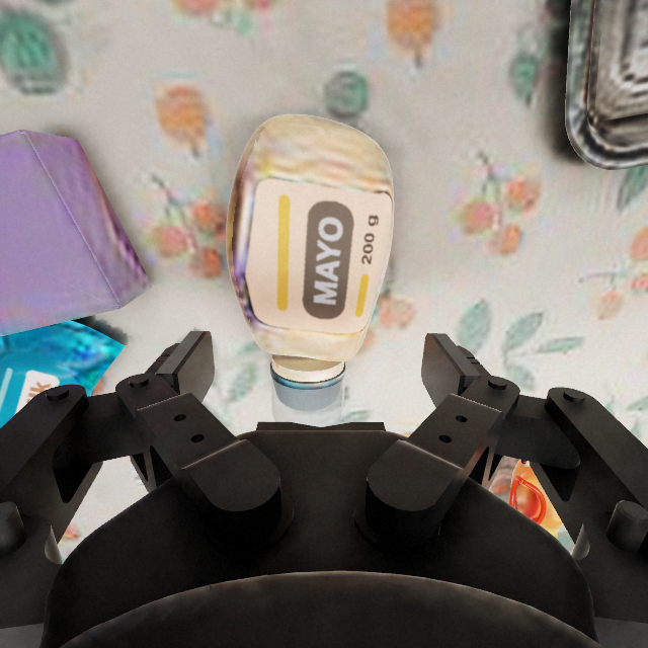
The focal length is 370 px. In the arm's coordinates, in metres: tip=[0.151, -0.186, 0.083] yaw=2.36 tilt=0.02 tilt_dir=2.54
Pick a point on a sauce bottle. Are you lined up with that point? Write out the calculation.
Sauce bottle: at (316, 307)
Going straight down, the gripper lands at: (317, 323)
Gap right in the picture ≈ 0.000 m
Gap up in the picture ≈ 0.008 m
Picture right, in the arm's axes = (cos(yaw), sin(yaw)) = (cos(2.36), sin(2.36)) = (-0.710, 0.704)
Picture up, in the arm's axes = (-sin(yaw), cos(yaw)) = (-0.704, -0.710)
Move = gap right × picture right + gap up × picture up = 0.000 × (-0.710, 0.704) + 0.008 × (-0.704, -0.710) = (-0.006, -0.006) m
New position = tip + move = (0.151, -0.186) + (-0.006, -0.006) = (0.145, -0.192) m
Distance to move = √((-0.006)² + (-0.006)²) = 0.008 m
Lined up (within 0.02 m)? 0.008 < 0.02, so yes
